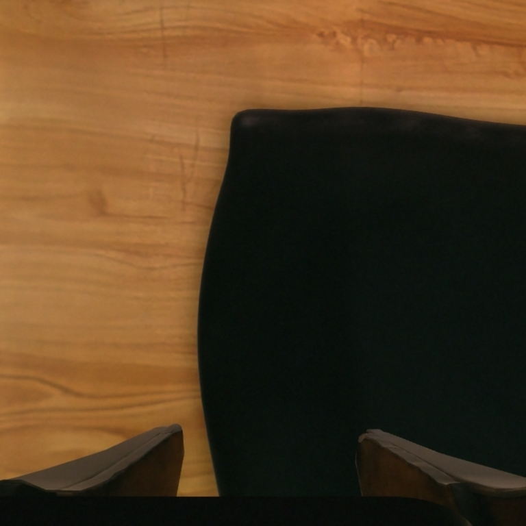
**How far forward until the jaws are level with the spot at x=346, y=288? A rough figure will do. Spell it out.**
Two inches

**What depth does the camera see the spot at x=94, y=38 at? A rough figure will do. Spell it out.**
Seven inches

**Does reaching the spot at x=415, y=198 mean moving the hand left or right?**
Right

